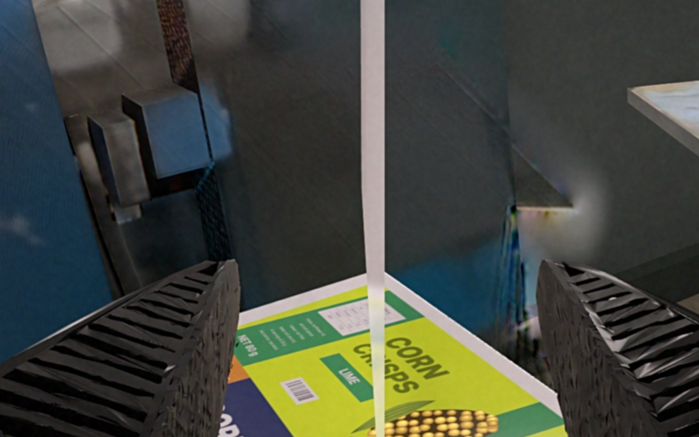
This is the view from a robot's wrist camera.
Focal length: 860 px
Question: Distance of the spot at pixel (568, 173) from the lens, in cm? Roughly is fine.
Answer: approximately 203 cm

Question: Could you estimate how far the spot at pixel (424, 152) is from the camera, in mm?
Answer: approximately 1793 mm

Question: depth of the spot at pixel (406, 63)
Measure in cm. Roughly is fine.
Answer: approximately 172 cm

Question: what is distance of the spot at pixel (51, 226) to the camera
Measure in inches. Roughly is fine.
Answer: approximately 58 in

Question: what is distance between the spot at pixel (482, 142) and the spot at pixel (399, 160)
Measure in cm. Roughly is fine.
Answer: approximately 20 cm

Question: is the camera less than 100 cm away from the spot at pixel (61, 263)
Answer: no

